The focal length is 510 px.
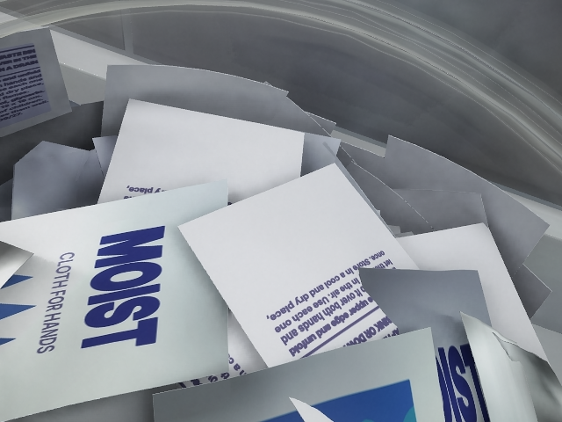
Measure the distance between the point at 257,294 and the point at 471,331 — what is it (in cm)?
4.8

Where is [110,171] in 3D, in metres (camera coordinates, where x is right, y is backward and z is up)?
(-0.045, -0.137, 0.010)

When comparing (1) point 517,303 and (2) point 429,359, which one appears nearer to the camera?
(2) point 429,359

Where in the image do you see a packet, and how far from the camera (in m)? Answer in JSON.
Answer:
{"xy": [289, 280], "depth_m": 0.119}

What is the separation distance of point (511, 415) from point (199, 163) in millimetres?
96

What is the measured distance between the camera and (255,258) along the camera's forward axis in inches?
4.72

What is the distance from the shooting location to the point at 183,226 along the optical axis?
0.119m

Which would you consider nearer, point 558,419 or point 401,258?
point 558,419

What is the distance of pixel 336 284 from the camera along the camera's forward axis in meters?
0.123

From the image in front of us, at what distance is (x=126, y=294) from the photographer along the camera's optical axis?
0.112 m

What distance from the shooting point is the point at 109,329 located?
106mm

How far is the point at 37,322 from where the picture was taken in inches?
4.06

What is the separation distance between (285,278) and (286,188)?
28mm

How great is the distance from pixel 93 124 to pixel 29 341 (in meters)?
0.080

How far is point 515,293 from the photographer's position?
0.144 m

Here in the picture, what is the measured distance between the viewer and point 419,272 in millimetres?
129

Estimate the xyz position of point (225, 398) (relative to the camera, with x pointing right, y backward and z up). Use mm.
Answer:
(-11, -102, -37)
